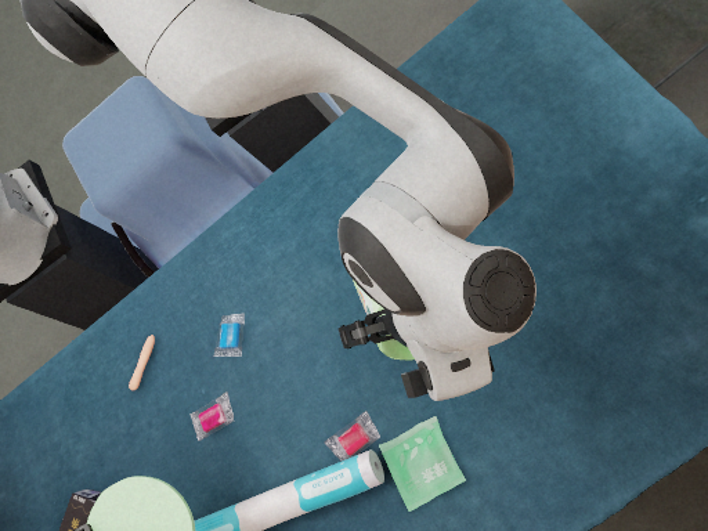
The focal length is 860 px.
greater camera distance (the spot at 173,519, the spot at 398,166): the spot at 173,519
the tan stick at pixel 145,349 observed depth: 135 cm
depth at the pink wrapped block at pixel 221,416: 126 cm
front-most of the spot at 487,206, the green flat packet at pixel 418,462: the spot at 487,206
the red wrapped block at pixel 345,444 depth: 117 cm
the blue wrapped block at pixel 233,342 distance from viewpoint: 129 cm
